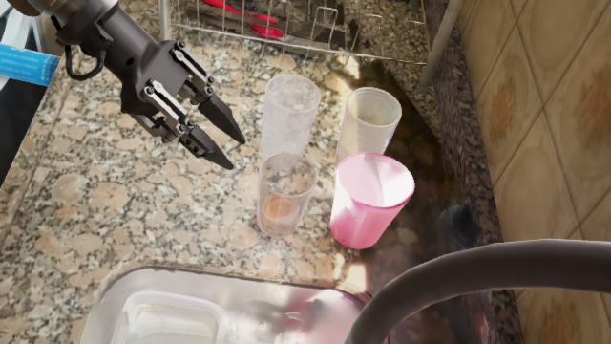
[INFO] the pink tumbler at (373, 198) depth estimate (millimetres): 757
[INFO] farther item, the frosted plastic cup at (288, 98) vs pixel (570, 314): frosted plastic cup at (288, 98)
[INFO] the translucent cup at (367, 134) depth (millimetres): 735
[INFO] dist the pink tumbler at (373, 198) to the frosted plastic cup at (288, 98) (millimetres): 165
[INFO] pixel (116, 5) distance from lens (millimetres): 541
